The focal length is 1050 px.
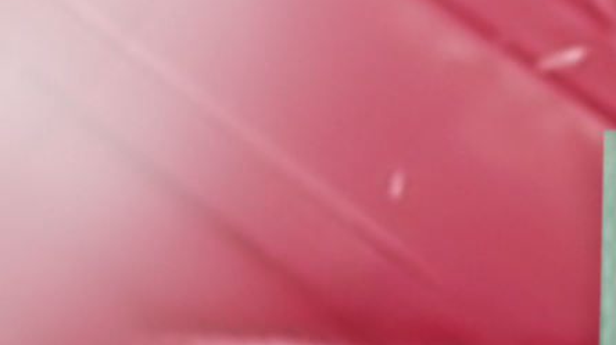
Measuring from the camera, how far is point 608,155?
4.75 inches

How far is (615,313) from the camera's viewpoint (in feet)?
0.383

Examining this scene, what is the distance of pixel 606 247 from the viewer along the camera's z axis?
4.67 inches

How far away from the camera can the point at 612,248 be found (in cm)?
11.8
